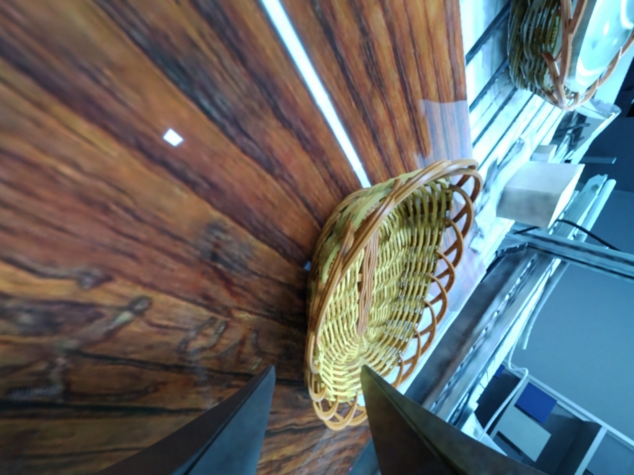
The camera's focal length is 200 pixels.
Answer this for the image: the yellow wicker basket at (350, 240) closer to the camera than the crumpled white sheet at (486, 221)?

Yep.

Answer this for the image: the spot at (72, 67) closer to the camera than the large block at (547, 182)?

Yep.

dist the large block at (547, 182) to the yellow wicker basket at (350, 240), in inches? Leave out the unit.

13

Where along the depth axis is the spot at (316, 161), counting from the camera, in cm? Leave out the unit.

11

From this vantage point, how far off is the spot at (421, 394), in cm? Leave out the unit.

39

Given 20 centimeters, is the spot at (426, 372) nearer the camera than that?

Nope.

